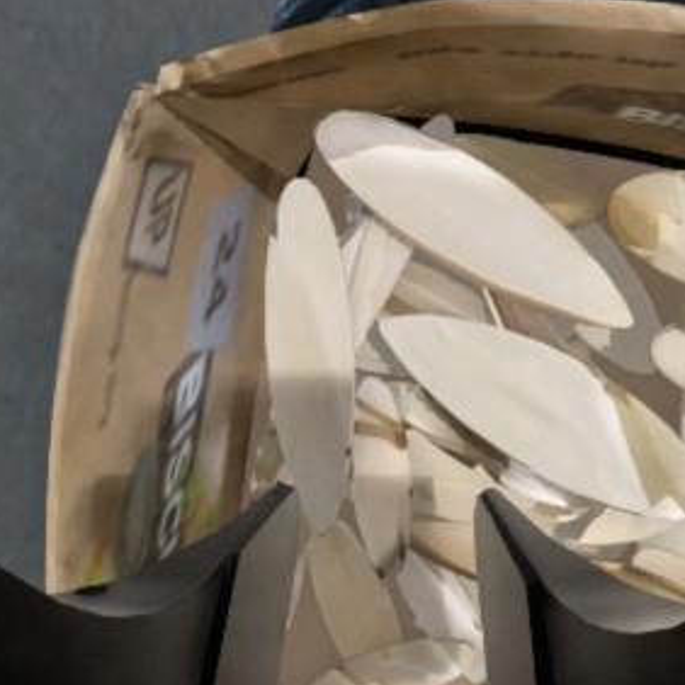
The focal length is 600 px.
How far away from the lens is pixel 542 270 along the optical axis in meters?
0.165

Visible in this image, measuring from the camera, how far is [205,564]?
9.1cm

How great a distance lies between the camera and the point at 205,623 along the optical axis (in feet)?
0.270

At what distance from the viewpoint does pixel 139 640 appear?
0.060 meters

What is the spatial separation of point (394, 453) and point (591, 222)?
0.337 feet

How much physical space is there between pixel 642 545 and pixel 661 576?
0.013 m

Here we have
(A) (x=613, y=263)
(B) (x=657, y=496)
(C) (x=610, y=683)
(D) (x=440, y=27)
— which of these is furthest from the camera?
(A) (x=613, y=263)

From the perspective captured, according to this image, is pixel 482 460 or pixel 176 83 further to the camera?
pixel 482 460

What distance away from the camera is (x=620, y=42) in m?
0.105

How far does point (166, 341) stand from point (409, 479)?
0.092 meters

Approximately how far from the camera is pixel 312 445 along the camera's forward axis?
0.192 meters

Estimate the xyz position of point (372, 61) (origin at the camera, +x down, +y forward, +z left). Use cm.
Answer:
(-6.7, 13.2, -0.7)

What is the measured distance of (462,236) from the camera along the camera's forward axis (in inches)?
6.78

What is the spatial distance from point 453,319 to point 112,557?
120mm

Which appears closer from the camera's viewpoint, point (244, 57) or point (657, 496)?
point (244, 57)

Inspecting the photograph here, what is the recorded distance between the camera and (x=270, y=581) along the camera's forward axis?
0.115m

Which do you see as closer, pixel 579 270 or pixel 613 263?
pixel 579 270

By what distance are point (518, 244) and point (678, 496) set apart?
0.293ft

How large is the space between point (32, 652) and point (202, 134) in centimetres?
14.2

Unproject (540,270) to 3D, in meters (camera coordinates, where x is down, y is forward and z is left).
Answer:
(-0.021, 0.165, -0.056)

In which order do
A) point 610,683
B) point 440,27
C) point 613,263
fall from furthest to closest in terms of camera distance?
point 613,263, point 440,27, point 610,683

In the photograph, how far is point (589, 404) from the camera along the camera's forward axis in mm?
163

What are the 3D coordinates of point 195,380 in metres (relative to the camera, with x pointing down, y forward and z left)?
(0.012, 0.187, 0.047)
